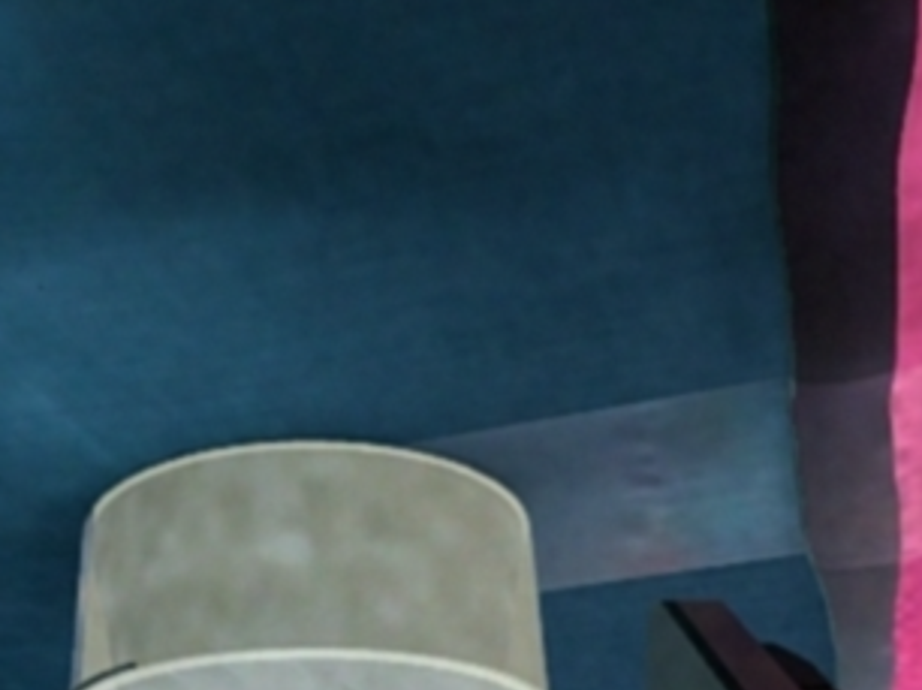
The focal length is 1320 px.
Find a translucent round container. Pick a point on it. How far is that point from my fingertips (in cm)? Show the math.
Where the fingertips would meet: at (305, 674), depth ~ 15.0 cm
Translucent round container: at (441, 580), depth ~ 14.4 cm
Ahead = object depth - fingertip depth = 14.4 - 15.0 = -0.6 cm
Right of the fingertips ~ 1.5 cm
Down from the fingertips ~ -1.2 cm
Straight-line distance = sqrt(ahead**2 + right**2 + down**2) = sqrt((-0.6)**2 + 1.5**2 + (-1.2)**2) = 2.0 cm
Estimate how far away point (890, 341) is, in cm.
12.7
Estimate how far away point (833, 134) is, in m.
0.101
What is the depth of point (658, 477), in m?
0.159
